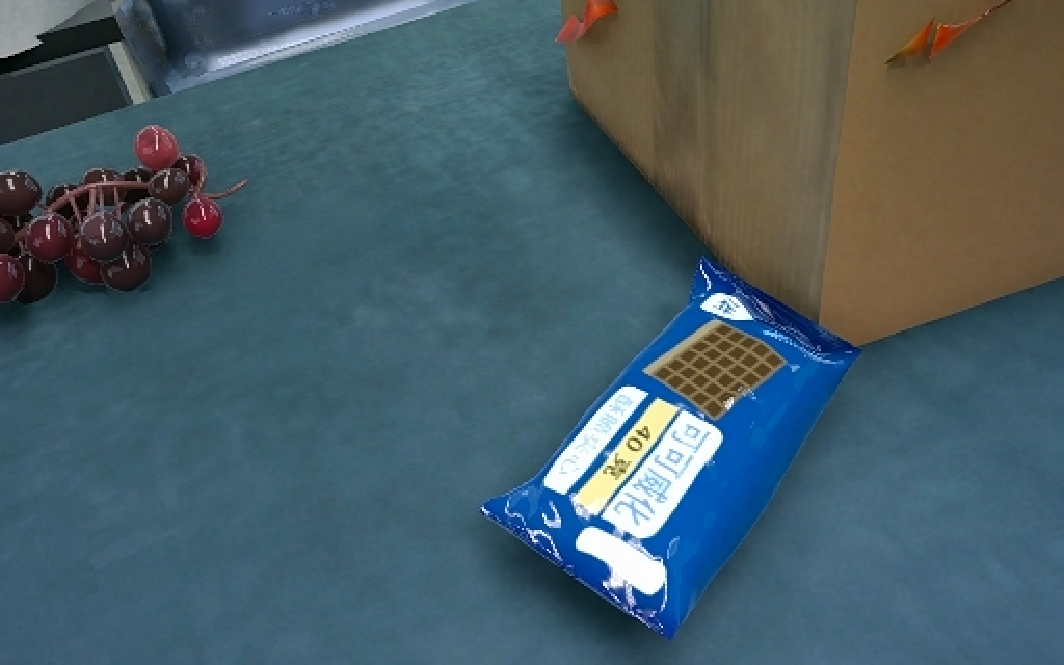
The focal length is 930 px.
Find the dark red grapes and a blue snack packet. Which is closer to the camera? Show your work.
Dark red grapes: pixel (111, 260), depth ≈ 36.9 cm
Blue snack packet: pixel (738, 352), depth ≈ 26.8 cm
Depths: 26.8 < 36.9
Closer: blue snack packet
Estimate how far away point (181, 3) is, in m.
0.648
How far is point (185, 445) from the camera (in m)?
0.310
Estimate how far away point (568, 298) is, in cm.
34.6
